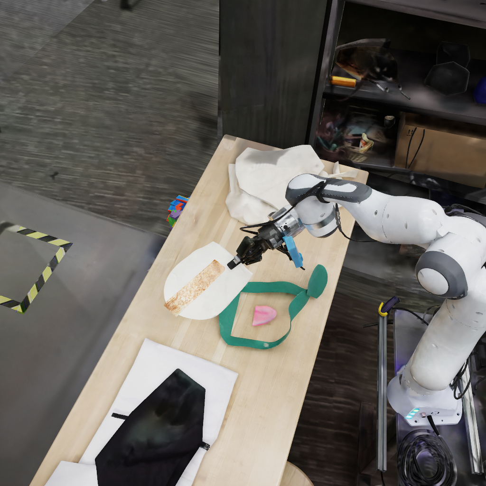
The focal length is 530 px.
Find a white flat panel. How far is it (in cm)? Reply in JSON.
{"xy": [200, 287], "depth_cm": 149.8}
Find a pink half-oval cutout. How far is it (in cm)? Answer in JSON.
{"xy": [261, 315], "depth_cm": 165.8}
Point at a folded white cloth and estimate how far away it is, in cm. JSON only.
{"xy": [155, 370], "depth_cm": 152.6}
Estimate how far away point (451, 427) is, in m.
1.574
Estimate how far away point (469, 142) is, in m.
2.226
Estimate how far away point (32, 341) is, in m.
2.692
